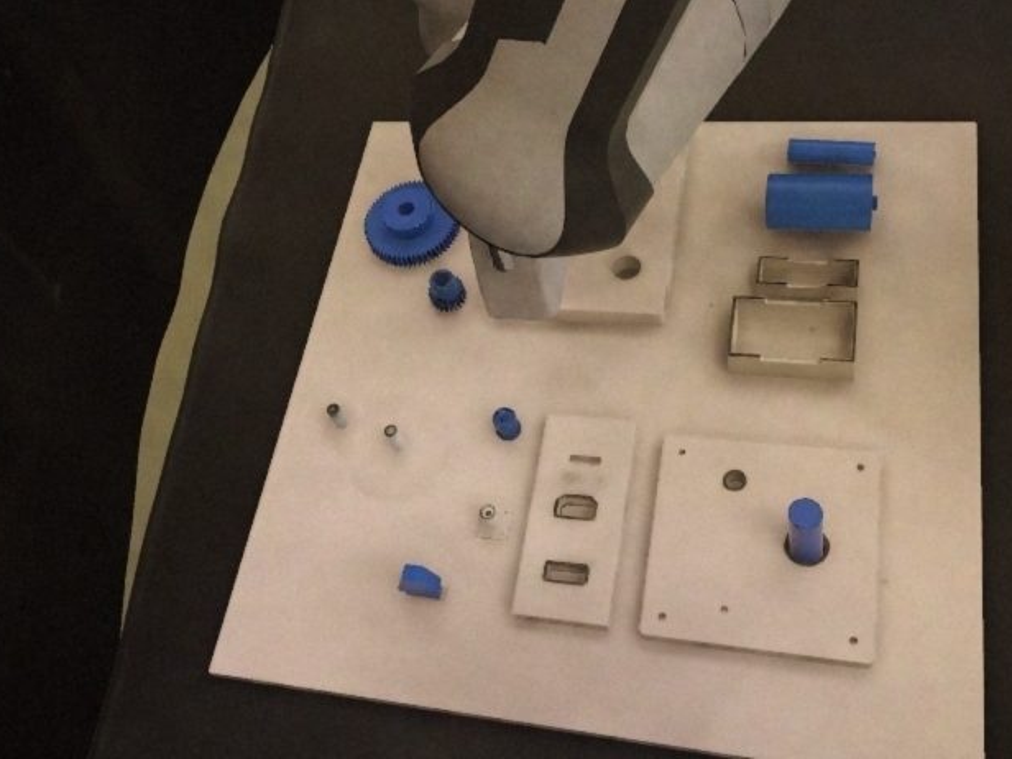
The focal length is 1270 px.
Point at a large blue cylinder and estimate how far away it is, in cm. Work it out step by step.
Pixel: (853, 207)
Edges: (765, 202), (877, 202)
Apparent size = 877 - 765 = 112 px
Physical size ≈ 6.1 cm
Depth = focal length × physical size / apparent size = 1270 × 6.1 / 112 = 69.2 cm
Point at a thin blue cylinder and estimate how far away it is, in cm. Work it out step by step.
Pixel: (812, 155)
Edges: (787, 150), (875, 154)
Apparent size = √((875 - 787)² + (154 - 150)²) = 88 px
Physical size ≈ 5.0 cm
Depth = focal length × physical size / apparent size = 1270 × 5.0 / 88 = 72.2 cm
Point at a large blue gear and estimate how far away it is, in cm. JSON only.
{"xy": [393, 224], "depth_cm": 79.6}
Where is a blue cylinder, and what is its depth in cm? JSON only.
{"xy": [802, 549], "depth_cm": 61.6}
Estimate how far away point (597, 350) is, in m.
0.733
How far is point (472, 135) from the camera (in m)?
0.446
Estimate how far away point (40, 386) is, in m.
1.449
